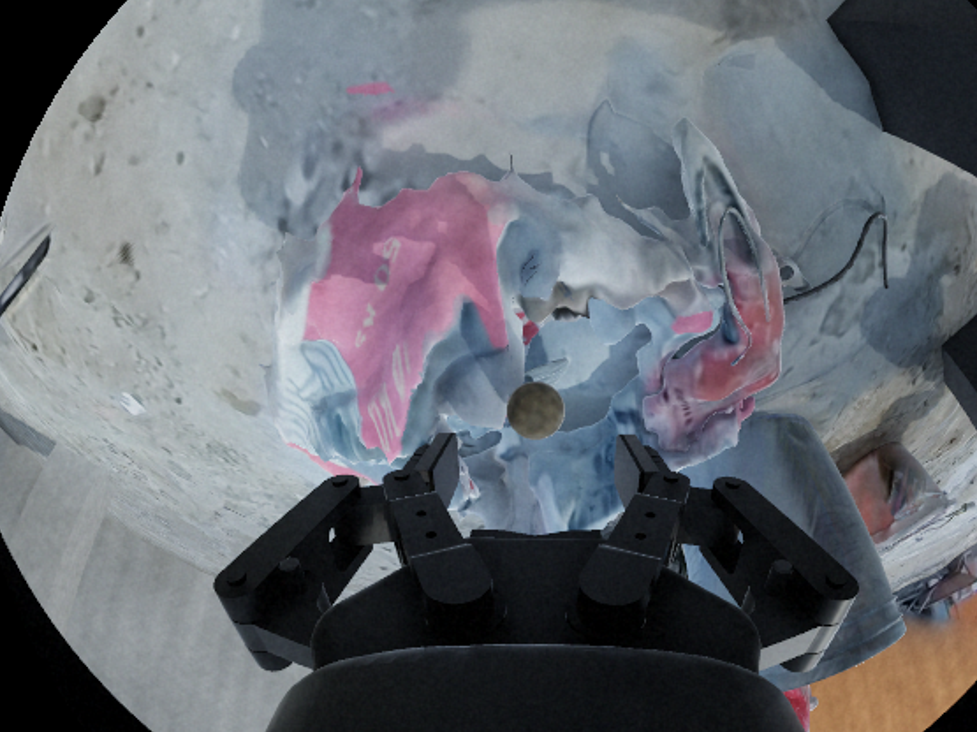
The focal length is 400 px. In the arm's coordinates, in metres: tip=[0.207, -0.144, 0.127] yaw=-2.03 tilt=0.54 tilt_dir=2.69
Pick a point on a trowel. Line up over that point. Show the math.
Trowel: at (537, 391)
Where the gripper would land: (537, 274)
Error right in the image ~ 0.000 m
Error up in the image ~ -0.004 m
Image right, in the arm's axes = (cos(yaw), sin(yaw)) = (cos(-2.03), sin(-2.03)) = (-0.443, -0.896)
Image up, in the arm's axes = (-sin(yaw), cos(yaw)) = (0.896, -0.443)
Move = error right * image right + error up * image up = 0.000 * (-0.443, -0.896) + (-0.004) * (0.896, -0.443) = (-0.004, 0.002) m
New position = tip + move = (0.207, -0.144) + (-0.004, 0.002) = (0.203, -0.142) m
Distance to move = sqrt((-0.004)**2 + 0.002**2) = 0.004 m
Already lined up (within 0.02 m)? 0.004 < 0.02, so yes
